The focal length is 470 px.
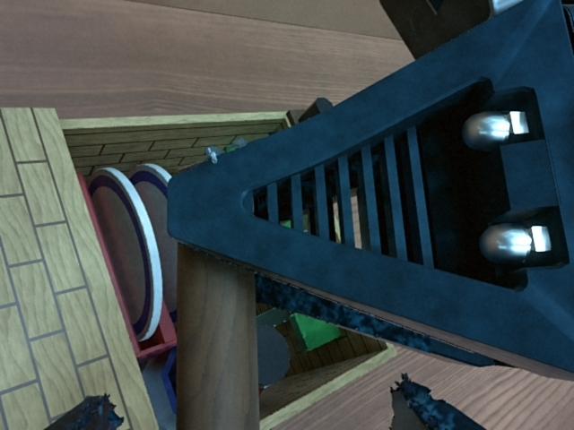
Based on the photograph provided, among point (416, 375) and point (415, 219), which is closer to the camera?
point (415, 219)

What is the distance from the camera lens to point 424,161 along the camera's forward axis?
9.8 cm

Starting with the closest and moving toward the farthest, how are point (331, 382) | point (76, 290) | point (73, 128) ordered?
point (76, 290) → point (73, 128) → point (331, 382)

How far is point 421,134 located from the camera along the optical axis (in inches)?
3.91

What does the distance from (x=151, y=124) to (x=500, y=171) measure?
235 millimetres

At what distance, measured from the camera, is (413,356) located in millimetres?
507

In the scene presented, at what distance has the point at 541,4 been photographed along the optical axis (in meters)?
0.085

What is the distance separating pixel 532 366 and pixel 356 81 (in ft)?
2.064

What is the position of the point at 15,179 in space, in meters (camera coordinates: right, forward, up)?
(-0.122, 0.212, 0.016)

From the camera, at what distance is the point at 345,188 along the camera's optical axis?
0.301 feet

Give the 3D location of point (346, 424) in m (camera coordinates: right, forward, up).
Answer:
(0.054, 0.427, -0.190)

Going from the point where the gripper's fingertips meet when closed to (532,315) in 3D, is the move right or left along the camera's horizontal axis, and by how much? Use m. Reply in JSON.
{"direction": "right", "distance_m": 0.045}

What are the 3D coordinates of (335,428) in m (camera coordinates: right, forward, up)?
(0.043, 0.419, -0.190)

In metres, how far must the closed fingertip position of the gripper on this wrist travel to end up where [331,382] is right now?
0.190

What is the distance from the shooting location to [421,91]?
88mm

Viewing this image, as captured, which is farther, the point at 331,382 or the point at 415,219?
the point at 331,382

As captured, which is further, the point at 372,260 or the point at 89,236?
the point at 89,236

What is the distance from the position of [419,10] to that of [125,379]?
0.182 meters

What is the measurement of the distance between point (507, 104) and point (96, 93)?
412mm

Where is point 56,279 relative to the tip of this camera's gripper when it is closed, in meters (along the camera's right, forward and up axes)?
(-0.093, 0.109, 0.011)

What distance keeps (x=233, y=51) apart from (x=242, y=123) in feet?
0.863

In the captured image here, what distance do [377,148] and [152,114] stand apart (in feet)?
1.285

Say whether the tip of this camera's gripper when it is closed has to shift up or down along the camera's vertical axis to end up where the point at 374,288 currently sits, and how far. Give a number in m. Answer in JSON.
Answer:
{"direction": "up", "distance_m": 0.026}

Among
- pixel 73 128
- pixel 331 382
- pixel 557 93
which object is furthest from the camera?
pixel 331 382

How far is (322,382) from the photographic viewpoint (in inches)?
11.13

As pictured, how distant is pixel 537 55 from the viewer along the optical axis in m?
0.083

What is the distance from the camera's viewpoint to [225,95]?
516 millimetres
